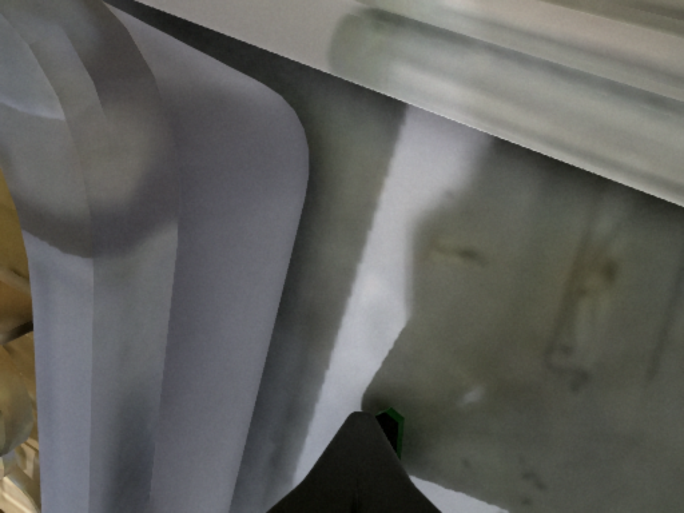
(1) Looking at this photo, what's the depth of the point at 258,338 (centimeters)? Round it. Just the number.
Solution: 11
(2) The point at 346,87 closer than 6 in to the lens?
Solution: Yep.
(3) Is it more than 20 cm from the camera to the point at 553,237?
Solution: Nope.
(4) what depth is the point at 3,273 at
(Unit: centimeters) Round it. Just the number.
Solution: 7
